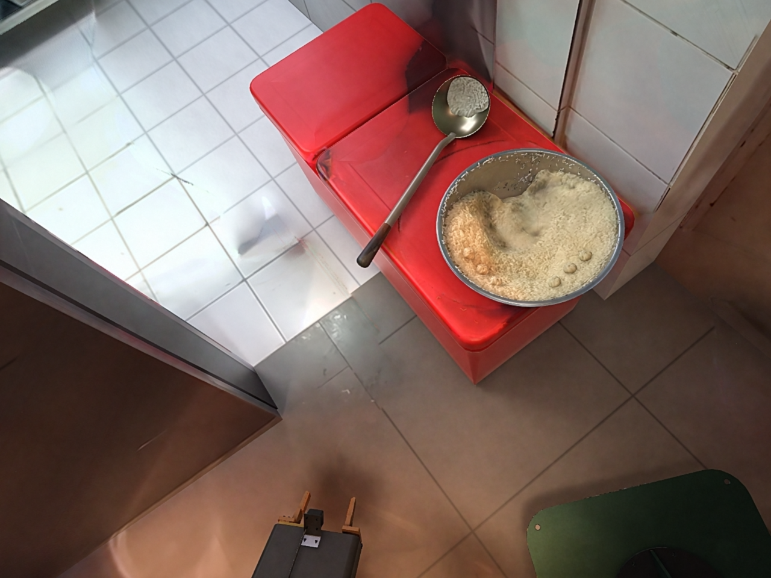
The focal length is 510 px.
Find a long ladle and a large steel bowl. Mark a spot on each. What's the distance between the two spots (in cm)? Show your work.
Long ladle: at (457, 107), depth ≈ 128.0 cm
Large steel bowl: at (509, 180), depth ≈ 113.7 cm
Difference across the image ≈ 23.4 cm
Depth difference = 128.0 - 113.7 = 14.3 cm
Straight-line distance = sqrt(difference across the image^2 + depth difference^2) = sqrt(23.4^2 + 14.3^2) = 27.4 cm
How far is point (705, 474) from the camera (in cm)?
116.2
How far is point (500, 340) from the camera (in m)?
1.227
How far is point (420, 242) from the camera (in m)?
1.170
